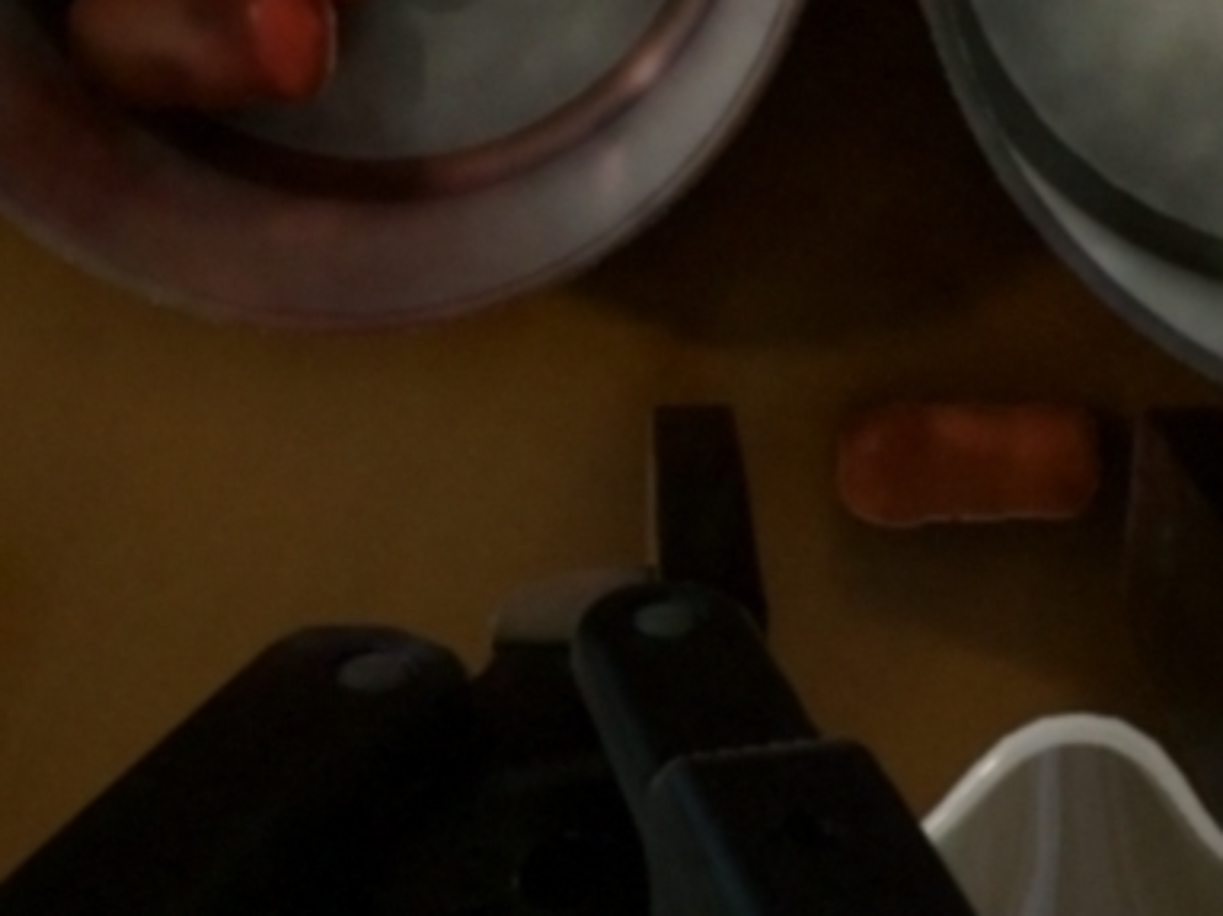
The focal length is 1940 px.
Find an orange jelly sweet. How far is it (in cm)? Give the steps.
Location: (1033, 467)
Endpoints: (840, 464), (1097, 464)
Span in pixels = 1097 - 840 = 257 px
True span: about 2.4 cm
Distance from the camera = focal length * true span / span in pixels = 1940 * 2.4 / 257 = 18.1 cm
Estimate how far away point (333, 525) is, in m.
0.189
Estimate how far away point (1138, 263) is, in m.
0.158
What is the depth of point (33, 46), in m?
0.165
